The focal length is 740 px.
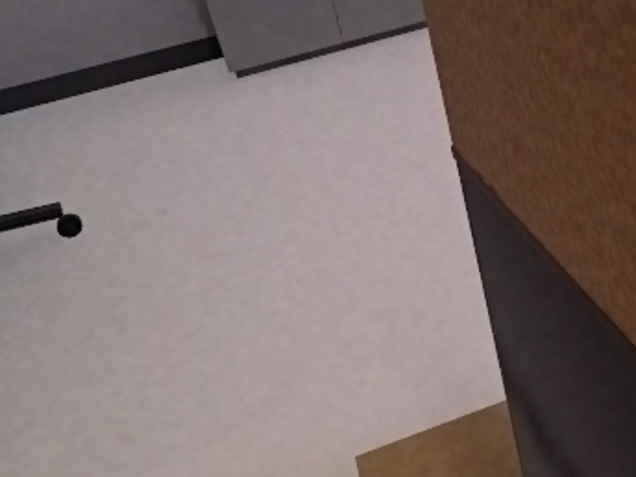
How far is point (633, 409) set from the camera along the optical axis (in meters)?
0.389

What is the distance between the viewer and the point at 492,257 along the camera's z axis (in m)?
0.602

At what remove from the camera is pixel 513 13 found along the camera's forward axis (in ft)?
1.201

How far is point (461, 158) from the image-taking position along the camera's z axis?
0.583 m

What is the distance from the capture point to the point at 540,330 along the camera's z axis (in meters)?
0.526

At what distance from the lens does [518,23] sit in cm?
36.2

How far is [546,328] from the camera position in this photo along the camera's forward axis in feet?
1.670

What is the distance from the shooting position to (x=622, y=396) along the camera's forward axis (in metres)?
0.399

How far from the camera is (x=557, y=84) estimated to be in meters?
0.338
